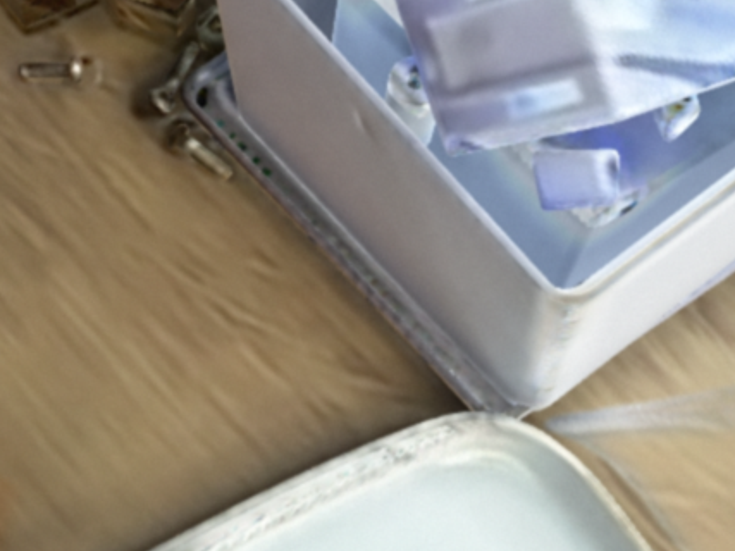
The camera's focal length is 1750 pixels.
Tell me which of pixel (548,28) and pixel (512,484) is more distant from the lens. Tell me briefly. The more distant is pixel (512,484).
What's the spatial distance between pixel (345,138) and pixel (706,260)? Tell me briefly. Straight line: 0.049 m.
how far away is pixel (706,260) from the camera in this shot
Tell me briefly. Its depth is about 0.224 m.
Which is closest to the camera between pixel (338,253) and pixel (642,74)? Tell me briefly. The nearer one is pixel (642,74).
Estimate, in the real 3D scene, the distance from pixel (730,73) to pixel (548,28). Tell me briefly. Looks like 0.023 m.
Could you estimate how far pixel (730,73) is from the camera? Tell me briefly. About 0.194 m.
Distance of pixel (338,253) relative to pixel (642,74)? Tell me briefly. Best guess: 0.064 m.
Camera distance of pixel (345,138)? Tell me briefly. Maybe 0.213 m.
